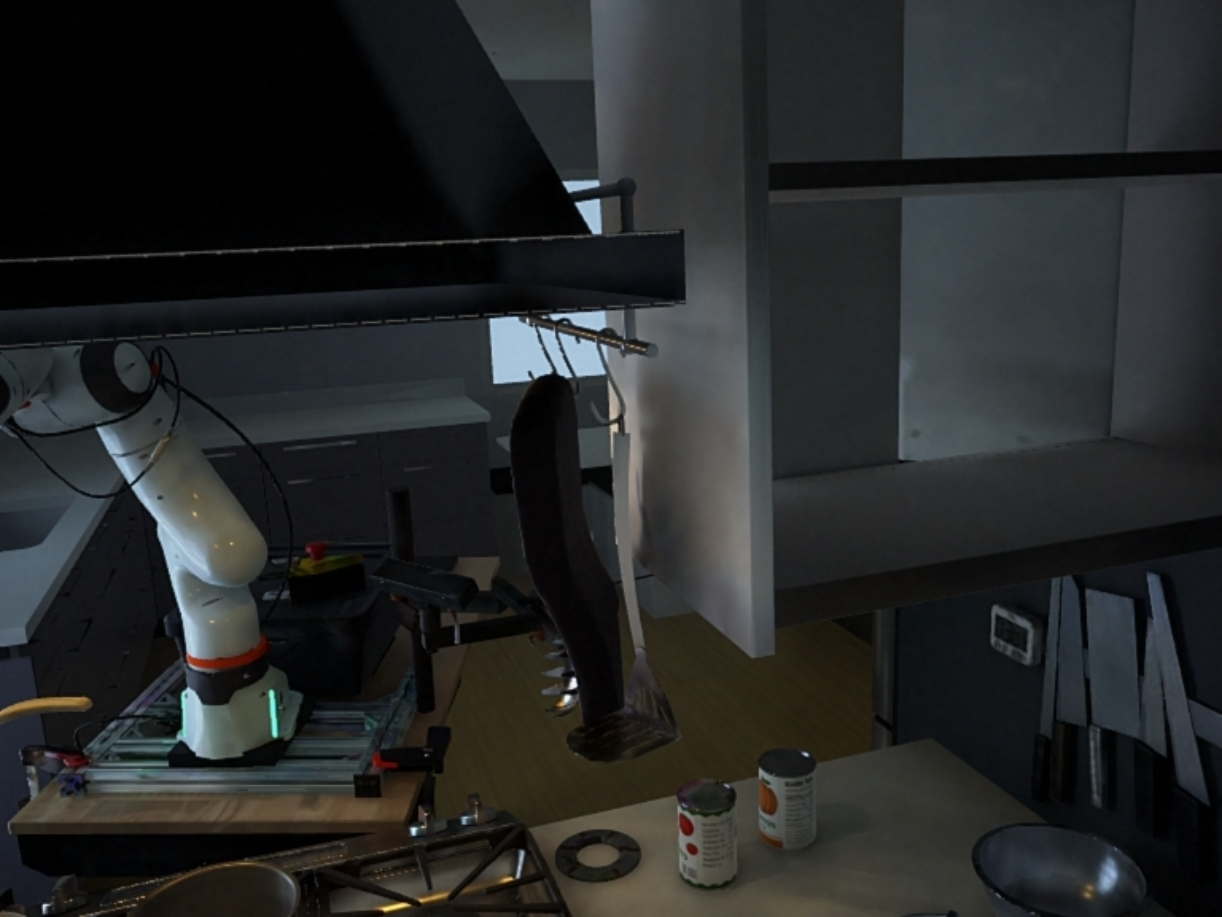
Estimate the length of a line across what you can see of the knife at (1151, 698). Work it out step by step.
Physical size ≈ 26.2 cm
Opposite edges: (1151, 617), (1151, 837)
Apparent size = 837 - 617 = 220 px
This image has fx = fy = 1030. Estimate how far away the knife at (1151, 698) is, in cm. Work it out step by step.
Depth = focal length · physical size / apparent size = 1030 · 26.2 / 220 = 122.7 cm
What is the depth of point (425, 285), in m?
1.100
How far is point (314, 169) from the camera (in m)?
0.927
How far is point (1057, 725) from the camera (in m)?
1.335
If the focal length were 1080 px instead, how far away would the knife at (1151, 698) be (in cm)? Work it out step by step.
Depth = focal length · physical size / apparent size = 1080 · 26.2 / 220 = 128.6 cm
